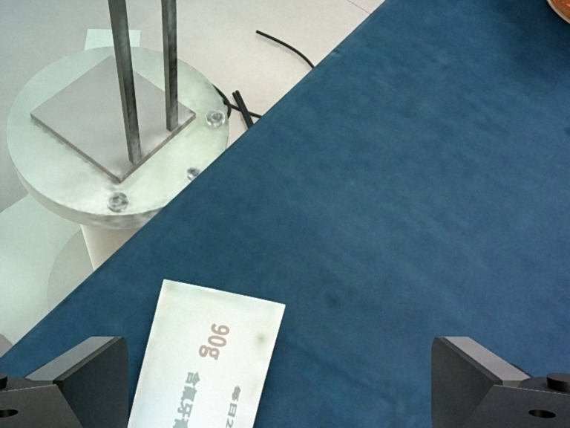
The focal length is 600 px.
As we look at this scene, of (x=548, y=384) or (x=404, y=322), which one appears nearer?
(x=548, y=384)

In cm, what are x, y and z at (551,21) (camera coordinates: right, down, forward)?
(17.3, -12.5, 39.0)

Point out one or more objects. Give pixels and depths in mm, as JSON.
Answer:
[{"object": "white toothpaste tube", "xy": [218, 359], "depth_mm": 235}]

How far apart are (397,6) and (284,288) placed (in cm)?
20.9

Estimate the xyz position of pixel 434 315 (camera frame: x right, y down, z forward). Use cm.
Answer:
(6.7, 4.5, 26.8)

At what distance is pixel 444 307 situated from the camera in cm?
27.1

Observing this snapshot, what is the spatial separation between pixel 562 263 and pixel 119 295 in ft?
0.683

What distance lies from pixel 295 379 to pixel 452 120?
171 millimetres

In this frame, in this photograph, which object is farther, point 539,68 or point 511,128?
point 539,68

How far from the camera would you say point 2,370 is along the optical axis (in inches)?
9.06

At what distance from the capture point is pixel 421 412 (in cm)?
24.5

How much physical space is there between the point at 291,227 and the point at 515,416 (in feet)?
0.736

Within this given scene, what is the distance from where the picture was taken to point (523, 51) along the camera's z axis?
1.214 feet

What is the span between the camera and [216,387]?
0.227 meters

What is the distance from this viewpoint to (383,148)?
0.314 metres

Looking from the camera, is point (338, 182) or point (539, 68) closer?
point (338, 182)

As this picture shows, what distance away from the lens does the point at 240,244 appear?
27.3 centimetres

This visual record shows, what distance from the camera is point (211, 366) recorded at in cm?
23.2
